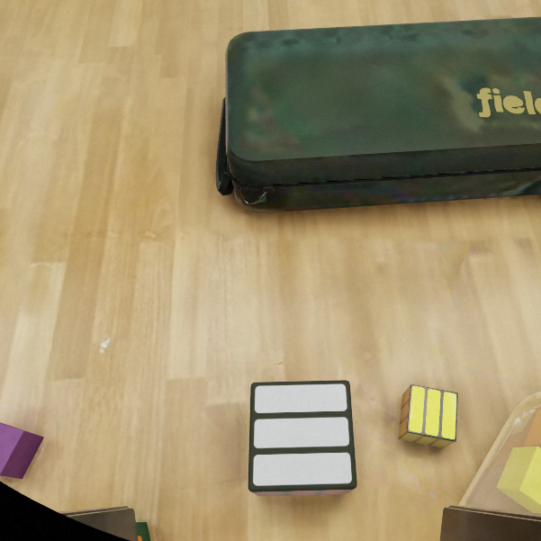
To reach pixel [390, 234], the hand has to go right.
The estimated depth of the puzzle cube near [317, 450] from the camera is 248 millimeters.
The side of the gripper that the puzzle cube near [317, 450] is on is the right.
To grasp pixel [89, 153], the jaws have to slide left.
